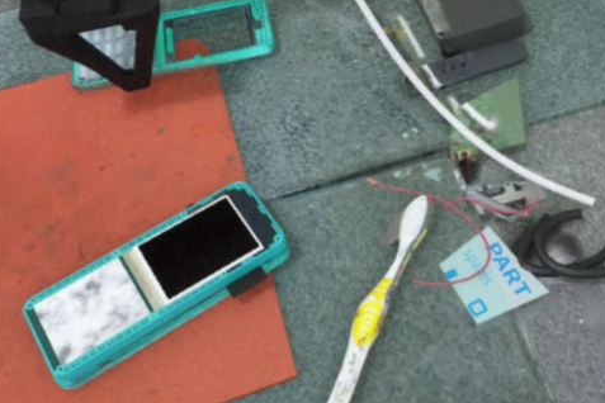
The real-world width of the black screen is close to 53 mm.
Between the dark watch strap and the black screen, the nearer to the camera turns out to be the black screen.
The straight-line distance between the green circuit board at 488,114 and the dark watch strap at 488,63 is 39 mm.
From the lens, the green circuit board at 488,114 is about 492 mm away.
